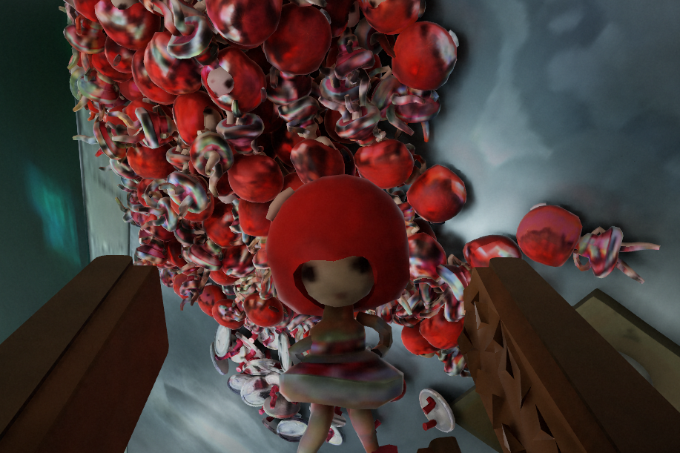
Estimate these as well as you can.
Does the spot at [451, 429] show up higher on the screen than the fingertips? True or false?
false
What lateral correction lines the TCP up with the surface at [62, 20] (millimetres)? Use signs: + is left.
+139
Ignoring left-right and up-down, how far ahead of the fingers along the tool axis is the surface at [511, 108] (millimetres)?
126
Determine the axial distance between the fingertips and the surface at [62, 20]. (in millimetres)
266
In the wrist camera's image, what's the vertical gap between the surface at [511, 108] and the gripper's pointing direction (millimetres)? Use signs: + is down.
-3
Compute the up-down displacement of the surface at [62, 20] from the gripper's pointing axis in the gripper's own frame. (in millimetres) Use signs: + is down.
-29
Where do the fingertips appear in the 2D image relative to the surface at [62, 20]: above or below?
below
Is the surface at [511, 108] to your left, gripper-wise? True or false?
false
